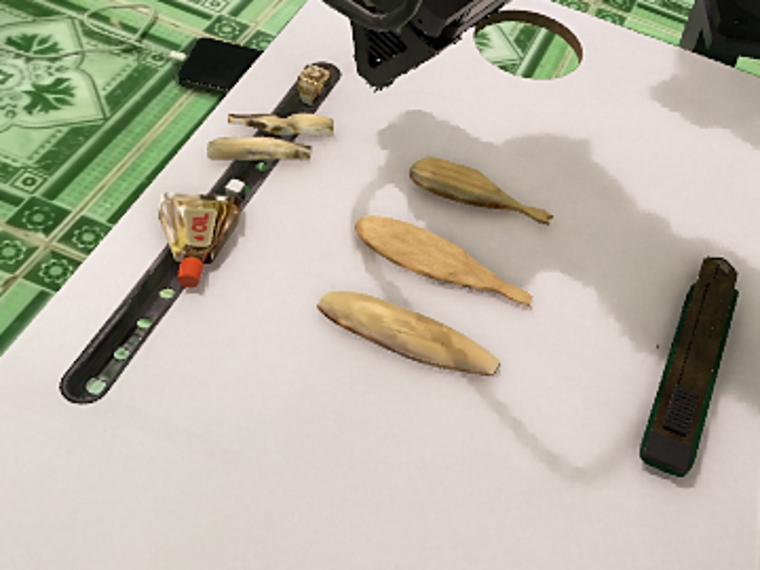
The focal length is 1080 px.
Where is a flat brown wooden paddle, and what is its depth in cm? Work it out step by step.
Pixel: (385, 239)
Edge pixels: (356, 220), (528, 306)
Span in the image = √((528 - 356)² + (306 - 220)²) = 192 px
True span ≈ 10.9 cm
Depth = focal length × true span / span in the image = 1080 × 10.9 / 192 = 61.3 cm
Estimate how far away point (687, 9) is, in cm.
130.0
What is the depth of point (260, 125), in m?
0.649
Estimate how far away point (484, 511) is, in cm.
51.3
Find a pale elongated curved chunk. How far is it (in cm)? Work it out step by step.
Pixel: (229, 144)
Edge pixels: (207, 148), (312, 148)
Span in the image = 312 - 207 = 105 px
True span ≈ 5.9 cm
Depth = focal length × true span / span in the image = 1080 × 5.9 / 105 = 60.7 cm
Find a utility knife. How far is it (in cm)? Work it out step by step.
Pixel: (672, 427)
Edge pixels: (667, 357), (717, 372)
Span in the image = √((717 - 667)² + (372 - 357)²) = 52 px
True span ≈ 2.8 cm
Depth = focal length × true span / span in the image = 1080 × 2.8 / 52 = 58.2 cm
